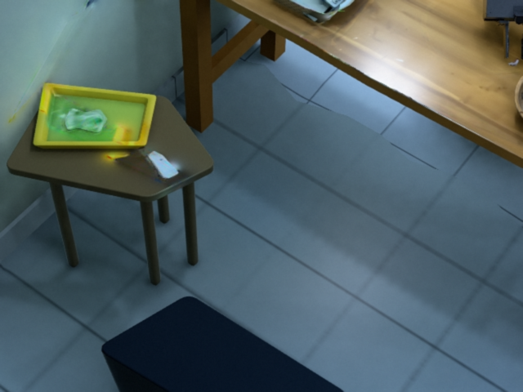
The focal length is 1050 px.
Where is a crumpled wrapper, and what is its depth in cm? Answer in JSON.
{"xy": [79, 119], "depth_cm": 292.0}
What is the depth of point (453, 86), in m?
2.696
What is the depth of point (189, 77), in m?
3.384
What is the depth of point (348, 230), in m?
3.353
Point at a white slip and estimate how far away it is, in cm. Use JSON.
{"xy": [167, 172], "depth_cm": 283.3}
